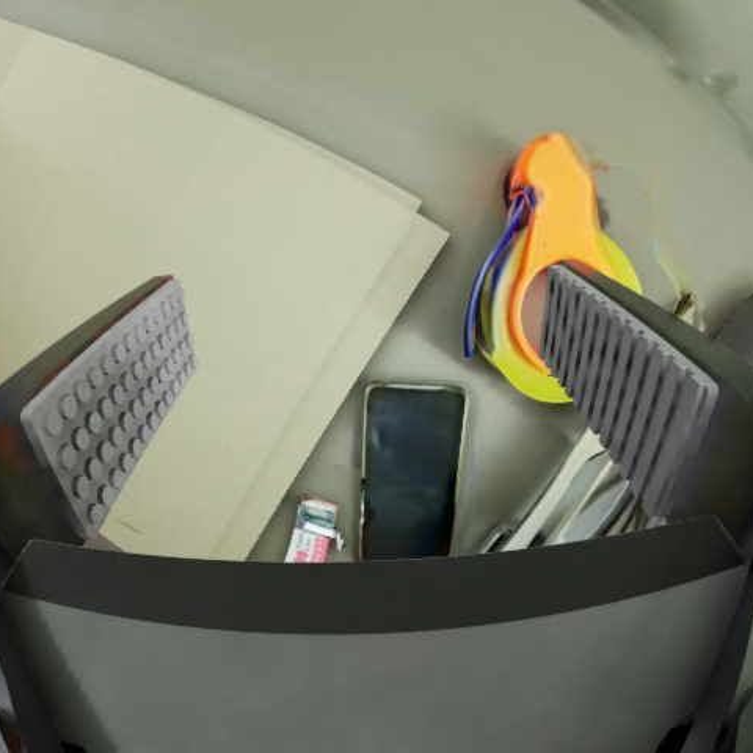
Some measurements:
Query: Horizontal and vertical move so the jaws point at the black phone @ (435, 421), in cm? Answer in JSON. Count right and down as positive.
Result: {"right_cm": 4.9, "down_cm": 15.3}
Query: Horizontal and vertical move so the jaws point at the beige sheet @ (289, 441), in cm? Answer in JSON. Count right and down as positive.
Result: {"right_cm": -6.2, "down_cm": 17.3}
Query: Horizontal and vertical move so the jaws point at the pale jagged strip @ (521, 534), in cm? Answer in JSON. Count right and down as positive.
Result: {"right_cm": 11.1, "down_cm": 21.9}
